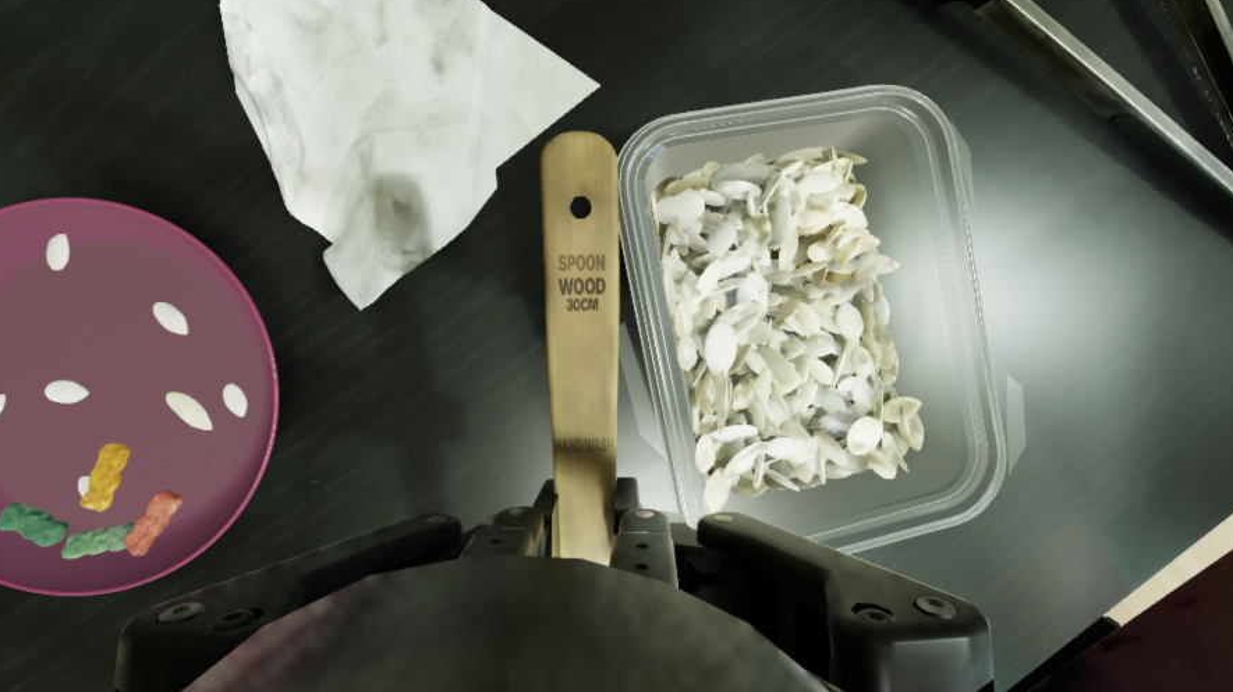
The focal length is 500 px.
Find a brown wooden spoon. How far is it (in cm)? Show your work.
Pixel: (591, 497)
Edges: (547, 349), (618, 348)
Size in the image = √((618 - 547)² + (349 - 348)²) = 71 px
True size ≈ 2.0 cm
Distance = focal length · true size / size in the image = 500 · 2.0 / 71 = 14.1 cm
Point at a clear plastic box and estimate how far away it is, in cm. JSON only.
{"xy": [913, 330], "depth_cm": 22.5}
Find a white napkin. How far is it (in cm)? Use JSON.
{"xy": [360, 16], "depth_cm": 24.4}
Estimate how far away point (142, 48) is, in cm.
25.1
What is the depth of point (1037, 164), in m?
0.266
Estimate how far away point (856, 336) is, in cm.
24.0
